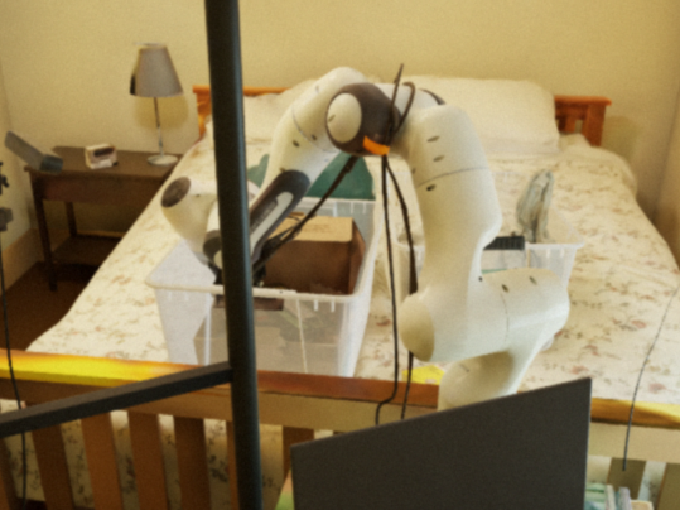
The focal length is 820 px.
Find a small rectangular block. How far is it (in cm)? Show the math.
Location: (97, 155)
Endpoints: (86, 158), (117, 153)
Span in pixels = sqrt((117 - 86)^2 + (158 - 153)^2) = 31 px
Actual span: about 12.7 cm
Distance = focal length * actual span / span in pixels = 820 * 12.7 / 31 = 335.9 cm
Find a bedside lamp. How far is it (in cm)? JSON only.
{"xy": [152, 68], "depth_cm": 323.6}
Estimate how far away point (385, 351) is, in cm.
175.1
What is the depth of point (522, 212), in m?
1.888
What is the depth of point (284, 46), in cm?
337.2
